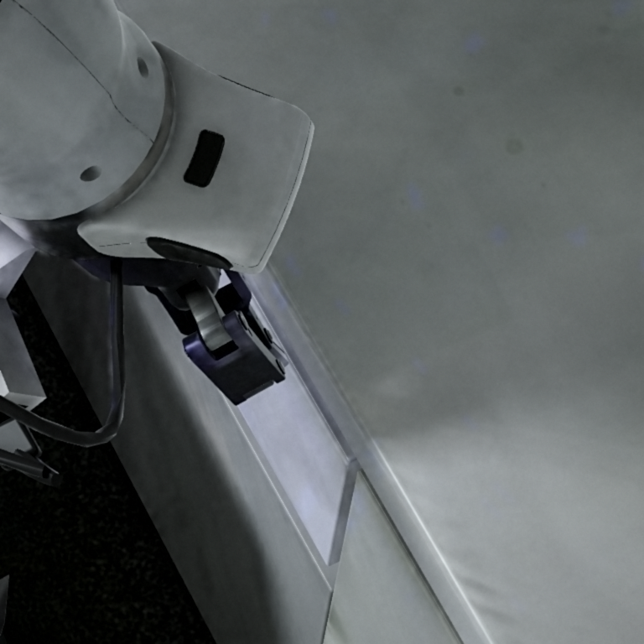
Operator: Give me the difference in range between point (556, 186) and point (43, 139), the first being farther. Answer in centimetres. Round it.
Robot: 30 cm
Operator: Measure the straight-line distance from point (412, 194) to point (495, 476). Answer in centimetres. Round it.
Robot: 15 cm
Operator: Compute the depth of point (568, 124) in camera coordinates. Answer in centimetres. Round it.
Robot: 95 cm
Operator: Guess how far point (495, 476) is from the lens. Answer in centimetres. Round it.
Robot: 87 cm
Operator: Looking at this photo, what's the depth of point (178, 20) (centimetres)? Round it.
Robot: 97 cm
